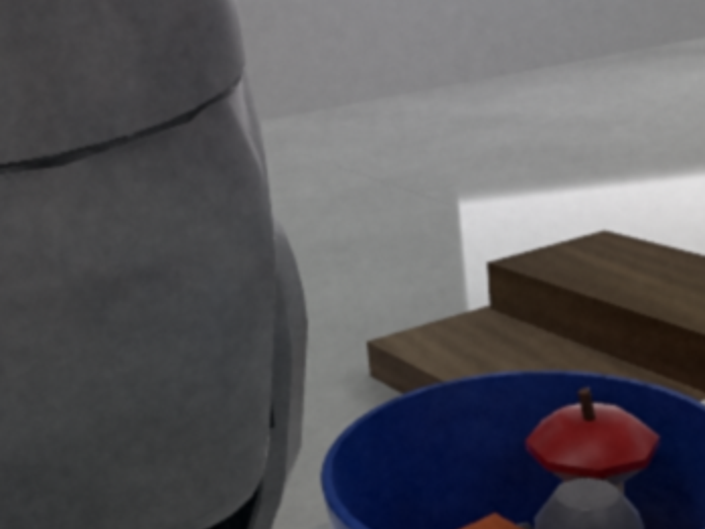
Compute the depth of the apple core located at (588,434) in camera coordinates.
336 mm
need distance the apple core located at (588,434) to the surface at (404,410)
66 mm
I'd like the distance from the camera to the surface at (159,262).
424 mm
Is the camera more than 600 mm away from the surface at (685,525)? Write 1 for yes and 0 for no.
0
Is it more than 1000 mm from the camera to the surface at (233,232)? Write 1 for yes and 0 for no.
0
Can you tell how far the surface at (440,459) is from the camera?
382 mm
